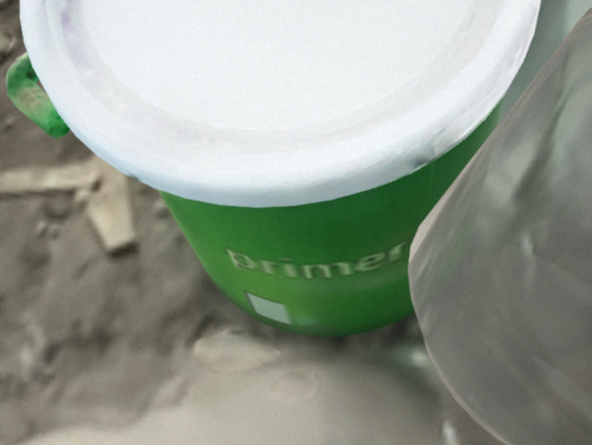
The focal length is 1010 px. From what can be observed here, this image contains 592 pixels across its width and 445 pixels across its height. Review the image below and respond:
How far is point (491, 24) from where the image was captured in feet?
1.306

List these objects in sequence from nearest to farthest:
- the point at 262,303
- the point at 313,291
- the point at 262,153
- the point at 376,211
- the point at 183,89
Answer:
1. the point at 262,153
2. the point at 183,89
3. the point at 376,211
4. the point at 313,291
5. the point at 262,303

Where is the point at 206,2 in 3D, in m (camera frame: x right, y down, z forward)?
(-0.037, -0.090, 0.414)

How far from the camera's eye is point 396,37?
39.5cm

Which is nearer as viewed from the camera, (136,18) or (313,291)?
(136,18)

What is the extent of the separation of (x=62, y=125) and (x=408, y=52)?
0.162 meters

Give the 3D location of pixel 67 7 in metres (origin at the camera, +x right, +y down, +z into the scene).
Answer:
(-0.096, -0.090, 0.426)

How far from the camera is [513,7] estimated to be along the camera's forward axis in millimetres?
388

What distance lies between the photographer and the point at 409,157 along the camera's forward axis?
37.2 centimetres

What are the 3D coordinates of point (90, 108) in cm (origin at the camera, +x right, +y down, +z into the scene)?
(-7.9, -4.3, 38.8)

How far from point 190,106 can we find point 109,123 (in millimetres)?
32

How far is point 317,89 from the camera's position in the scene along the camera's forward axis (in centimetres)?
38.8

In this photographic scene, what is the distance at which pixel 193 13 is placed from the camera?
1.352 ft

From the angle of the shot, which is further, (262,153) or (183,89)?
(183,89)

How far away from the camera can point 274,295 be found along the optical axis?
508 mm

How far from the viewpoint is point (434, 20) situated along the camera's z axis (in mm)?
397

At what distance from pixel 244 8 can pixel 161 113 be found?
5.7cm

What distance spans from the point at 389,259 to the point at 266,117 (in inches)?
4.63

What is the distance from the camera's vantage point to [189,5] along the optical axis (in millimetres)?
414

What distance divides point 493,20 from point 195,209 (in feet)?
0.484

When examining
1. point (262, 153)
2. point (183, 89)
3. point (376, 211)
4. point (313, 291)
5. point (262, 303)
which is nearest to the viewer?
point (262, 153)

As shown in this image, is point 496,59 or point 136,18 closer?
point 496,59

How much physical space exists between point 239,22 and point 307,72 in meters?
0.038
